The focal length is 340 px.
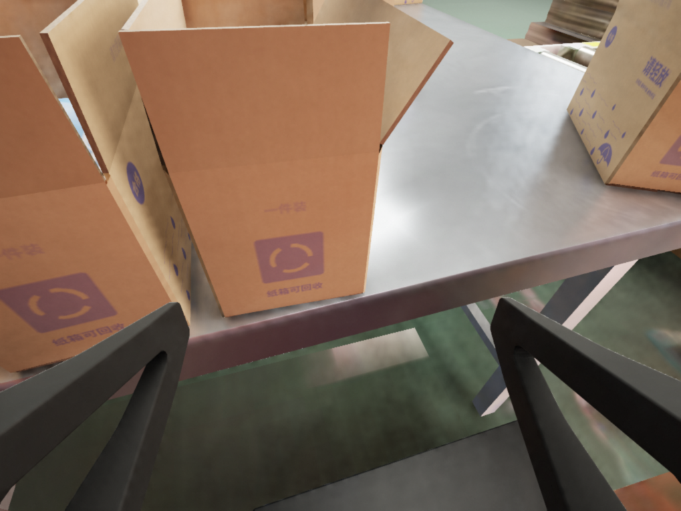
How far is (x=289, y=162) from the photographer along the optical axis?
0.455ft

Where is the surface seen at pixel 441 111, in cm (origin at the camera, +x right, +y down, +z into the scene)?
(12.4, -17.7, 41.7)

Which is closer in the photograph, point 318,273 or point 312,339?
point 318,273

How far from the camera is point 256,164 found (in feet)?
0.445

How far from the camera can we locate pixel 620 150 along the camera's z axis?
0.297 m

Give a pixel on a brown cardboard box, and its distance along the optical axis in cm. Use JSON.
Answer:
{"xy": [228, 76], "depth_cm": 11.2}

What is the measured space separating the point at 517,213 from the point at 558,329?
0.223 metres

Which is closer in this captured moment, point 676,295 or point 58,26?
point 58,26

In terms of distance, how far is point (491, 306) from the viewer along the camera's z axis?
1096mm

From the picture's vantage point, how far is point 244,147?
0.425 ft

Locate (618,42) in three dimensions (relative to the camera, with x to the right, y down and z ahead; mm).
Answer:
(273, -209, 334)

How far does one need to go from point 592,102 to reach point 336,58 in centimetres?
37.9

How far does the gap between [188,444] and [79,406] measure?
89.5 cm

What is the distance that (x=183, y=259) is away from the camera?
0.702ft

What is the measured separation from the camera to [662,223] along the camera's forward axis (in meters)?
0.274

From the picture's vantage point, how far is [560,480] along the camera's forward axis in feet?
0.269

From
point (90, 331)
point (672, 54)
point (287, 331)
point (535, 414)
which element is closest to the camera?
point (535, 414)

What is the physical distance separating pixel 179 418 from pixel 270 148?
91.1 cm
